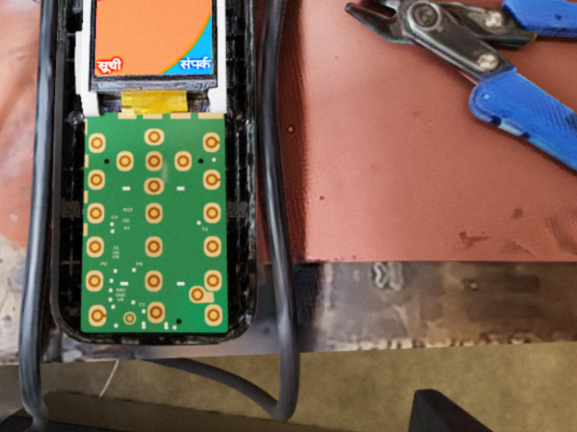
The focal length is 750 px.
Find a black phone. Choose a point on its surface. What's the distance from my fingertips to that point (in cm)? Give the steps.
Where the fingertips would meet: at (188, 423), depth ≈ 10.8 cm
Black phone: at (193, 206), depth ≈ 17.8 cm
Ahead = object depth - fingertip depth = 17.8 - 10.8 = 7.0 cm
Right of the fingertips ≈ 0.2 cm
Down from the fingertips ≈ -2.7 cm
Distance = √(ahead² + right² + down²) = √(7.0² + 0.2² + (-2.7)²) = 7.5 cm
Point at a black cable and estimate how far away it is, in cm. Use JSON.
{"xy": [282, 234], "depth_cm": 18.3}
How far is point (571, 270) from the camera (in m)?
0.190
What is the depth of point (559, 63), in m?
0.196
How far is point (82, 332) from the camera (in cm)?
17.4
